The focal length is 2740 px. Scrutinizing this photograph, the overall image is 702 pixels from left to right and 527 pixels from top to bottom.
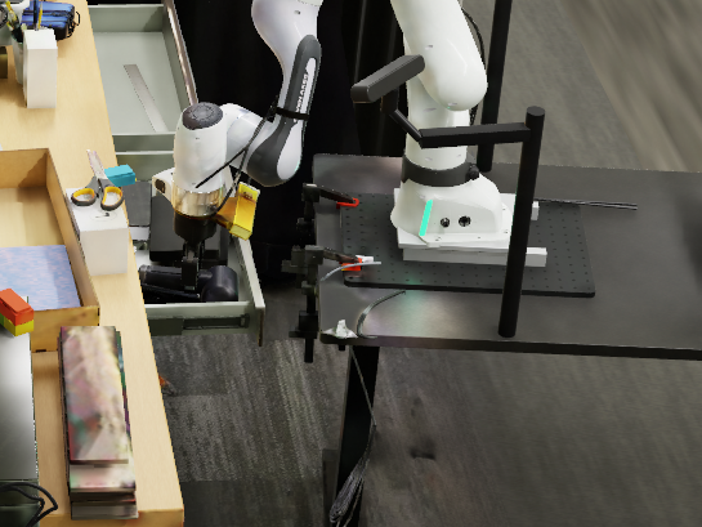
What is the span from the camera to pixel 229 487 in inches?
223.23

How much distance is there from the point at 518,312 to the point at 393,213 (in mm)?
355

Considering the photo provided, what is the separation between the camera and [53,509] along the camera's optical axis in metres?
3.83

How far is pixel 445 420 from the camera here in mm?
5924

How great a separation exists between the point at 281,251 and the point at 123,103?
40.92 inches

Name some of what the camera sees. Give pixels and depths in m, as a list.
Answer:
- white upright box (41,67): 4.957 m

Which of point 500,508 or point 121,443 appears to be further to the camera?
point 500,508

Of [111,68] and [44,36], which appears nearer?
[44,36]

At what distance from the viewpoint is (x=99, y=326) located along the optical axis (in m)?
4.32

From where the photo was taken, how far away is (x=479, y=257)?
499.0 centimetres

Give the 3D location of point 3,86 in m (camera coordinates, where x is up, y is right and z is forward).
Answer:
(0.325, -0.640, 5.060)

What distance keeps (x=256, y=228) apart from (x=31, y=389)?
93.13 inches

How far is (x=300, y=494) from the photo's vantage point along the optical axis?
567.0 cm

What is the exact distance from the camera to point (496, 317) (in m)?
4.88

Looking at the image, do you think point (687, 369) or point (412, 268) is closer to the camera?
point (412, 268)

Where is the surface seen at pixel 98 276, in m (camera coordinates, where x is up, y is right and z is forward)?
(-0.021, -0.419, 4.559)

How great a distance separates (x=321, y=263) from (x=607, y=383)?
1333 mm

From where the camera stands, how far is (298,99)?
459.2 centimetres
